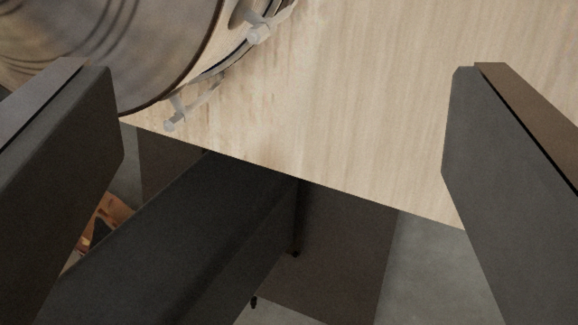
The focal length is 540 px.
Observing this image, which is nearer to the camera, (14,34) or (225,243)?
(14,34)

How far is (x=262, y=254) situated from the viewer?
796 mm

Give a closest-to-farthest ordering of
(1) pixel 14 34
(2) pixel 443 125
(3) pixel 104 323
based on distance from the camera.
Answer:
(1) pixel 14 34
(2) pixel 443 125
(3) pixel 104 323

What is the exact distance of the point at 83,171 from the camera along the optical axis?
63mm

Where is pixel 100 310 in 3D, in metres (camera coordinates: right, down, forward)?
(-0.203, 0.159, 0.586)

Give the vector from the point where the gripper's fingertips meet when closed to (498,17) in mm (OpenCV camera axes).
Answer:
(116, -73, 224)

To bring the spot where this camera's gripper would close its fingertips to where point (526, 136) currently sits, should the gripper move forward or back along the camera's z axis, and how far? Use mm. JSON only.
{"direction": "back", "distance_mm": 23}

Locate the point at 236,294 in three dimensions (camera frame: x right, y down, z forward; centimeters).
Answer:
(-7.2, 18.1, 74.2)

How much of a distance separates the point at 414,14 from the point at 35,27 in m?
0.210

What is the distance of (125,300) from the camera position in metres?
0.600

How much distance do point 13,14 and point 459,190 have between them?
279mm

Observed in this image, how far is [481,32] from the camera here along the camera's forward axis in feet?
1.006

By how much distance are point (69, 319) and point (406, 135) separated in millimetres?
419

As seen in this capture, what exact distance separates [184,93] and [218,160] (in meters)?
0.437

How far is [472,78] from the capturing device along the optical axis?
0.066m

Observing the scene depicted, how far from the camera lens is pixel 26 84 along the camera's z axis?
64mm

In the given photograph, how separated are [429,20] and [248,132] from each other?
0.520ft

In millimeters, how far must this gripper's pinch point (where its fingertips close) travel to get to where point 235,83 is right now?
325

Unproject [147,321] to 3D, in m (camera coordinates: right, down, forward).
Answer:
(-0.150, 0.169, 0.577)

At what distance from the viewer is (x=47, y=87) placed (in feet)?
0.209

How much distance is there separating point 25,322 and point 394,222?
807 mm

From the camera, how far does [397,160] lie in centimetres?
36.8

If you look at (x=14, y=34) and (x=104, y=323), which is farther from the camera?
(x=104, y=323)

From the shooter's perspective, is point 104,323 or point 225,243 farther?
point 225,243

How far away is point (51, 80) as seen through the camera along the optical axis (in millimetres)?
65

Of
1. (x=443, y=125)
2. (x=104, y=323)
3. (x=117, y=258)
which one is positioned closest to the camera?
(x=443, y=125)

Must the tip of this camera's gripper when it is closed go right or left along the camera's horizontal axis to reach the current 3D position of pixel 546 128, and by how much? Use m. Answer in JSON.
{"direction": "right", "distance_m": 0.027}
